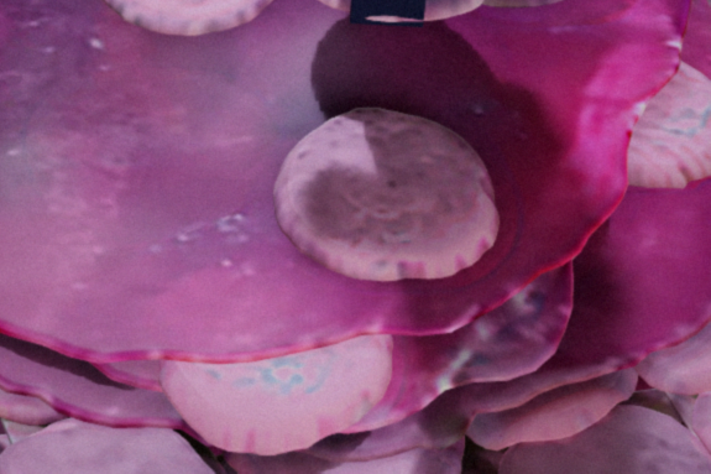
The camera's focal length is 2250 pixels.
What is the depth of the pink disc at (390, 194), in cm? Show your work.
Physical span ≈ 7.9 cm
Edge pixels: (273, 194), (494, 194)
Span in the image = 494 - 273 = 221 px
Depth = focal length · physical span / span in the image = 2250 · 7.9 / 221 = 80.4 cm
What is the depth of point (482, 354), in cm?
76.2
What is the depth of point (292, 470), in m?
0.737
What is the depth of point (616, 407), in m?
0.765
